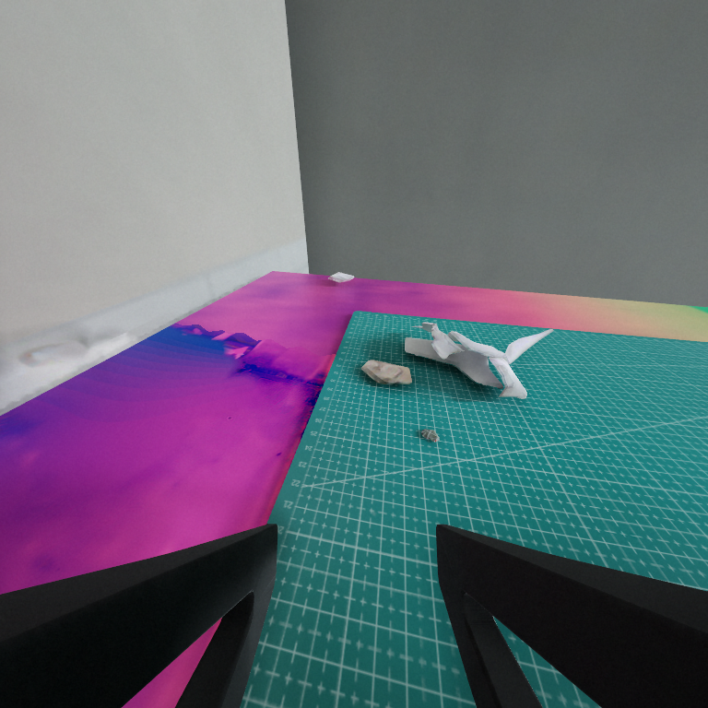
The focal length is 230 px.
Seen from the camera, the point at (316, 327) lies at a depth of 27 centimeters.
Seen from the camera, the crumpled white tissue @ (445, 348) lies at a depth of 18 centimeters.
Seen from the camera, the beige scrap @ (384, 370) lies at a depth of 18 centimeters.
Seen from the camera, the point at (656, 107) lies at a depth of 44 centimeters.
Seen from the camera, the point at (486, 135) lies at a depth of 50 centimeters.
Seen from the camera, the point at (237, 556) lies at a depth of 4 centimeters.
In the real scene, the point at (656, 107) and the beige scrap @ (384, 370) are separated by 77 centimeters, point to point.
